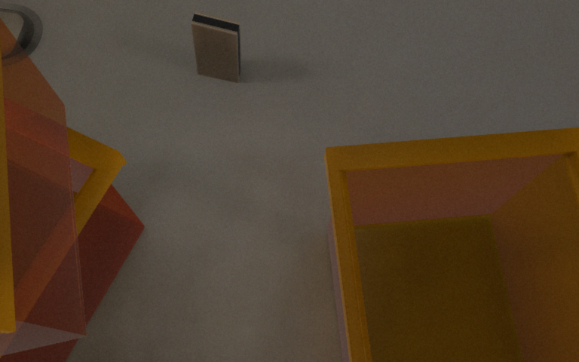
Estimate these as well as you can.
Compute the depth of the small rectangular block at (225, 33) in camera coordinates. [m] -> 0.413 m
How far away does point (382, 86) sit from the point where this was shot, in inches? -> 18.1 in
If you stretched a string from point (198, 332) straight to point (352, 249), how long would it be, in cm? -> 16.1 cm
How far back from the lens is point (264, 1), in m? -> 0.488 m
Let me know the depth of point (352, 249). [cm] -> 28.6 cm
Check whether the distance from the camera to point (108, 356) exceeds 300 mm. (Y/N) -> Y
